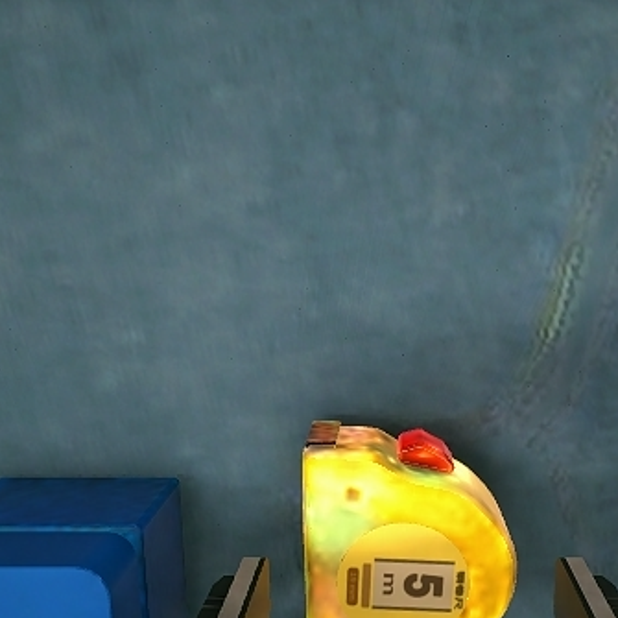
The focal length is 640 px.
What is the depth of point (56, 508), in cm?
19.7
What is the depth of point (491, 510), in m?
0.195
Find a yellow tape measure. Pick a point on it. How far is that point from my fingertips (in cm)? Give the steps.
Where the fingertips would meet: pixel (411, 574), depth ≈ 19.7 cm
Yellow tape measure: pixel (406, 598), depth ≈ 19.3 cm
Forward = object depth - fingertip depth = 19.3 - 19.7 = -0.4 cm
Right of the fingertips ≈ -0.2 cm
Down from the fingertips ≈ 0.6 cm
Total distance = √(forward² + right² + down²) = √((-0.4)² + (-0.2)² + 0.6²) = 0.7 cm
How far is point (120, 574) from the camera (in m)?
0.176
